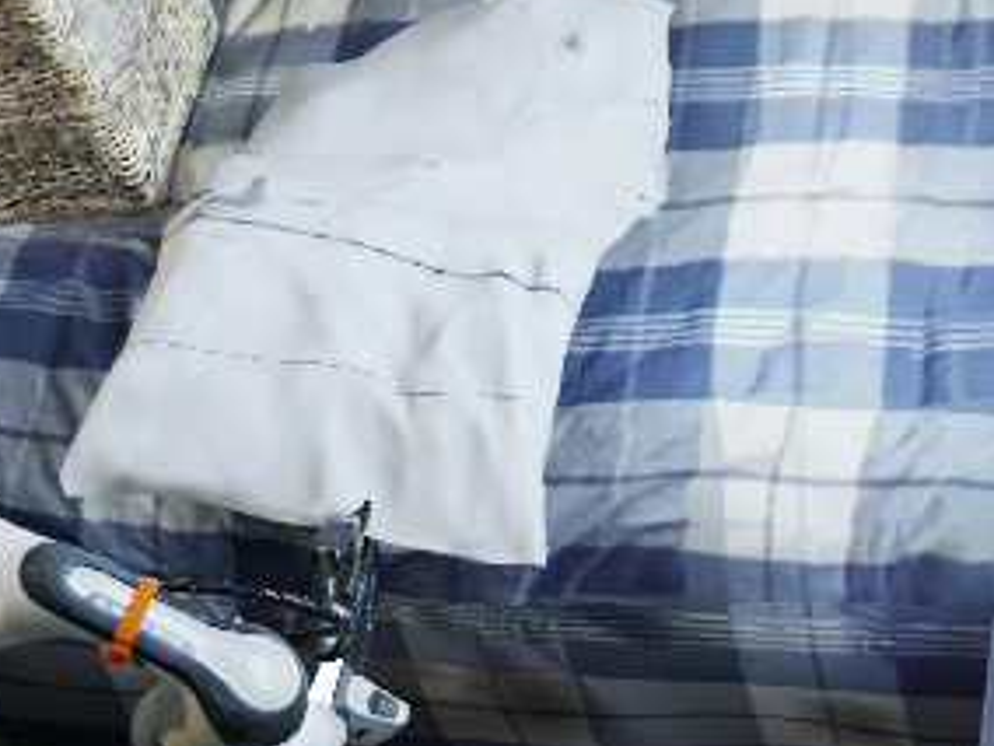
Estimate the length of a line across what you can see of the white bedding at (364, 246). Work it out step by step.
True size ≈ 40.3 cm
Edge pixels: (198, 192), (577, 317)
Apparent size = √((577 - 198)² + (317 - 192)²) = 399 px
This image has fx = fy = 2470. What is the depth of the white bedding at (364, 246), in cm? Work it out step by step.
Depth = focal length · true size / apparent size = 2470 · 40.3 / 399 = 249.5 cm
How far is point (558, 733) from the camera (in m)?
2.536
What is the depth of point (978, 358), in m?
2.329
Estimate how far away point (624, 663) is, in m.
2.422
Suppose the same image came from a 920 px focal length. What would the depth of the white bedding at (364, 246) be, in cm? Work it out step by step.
Depth = focal length · true size / apparent size = 920 · 40.3 / 399 = 92.9 cm
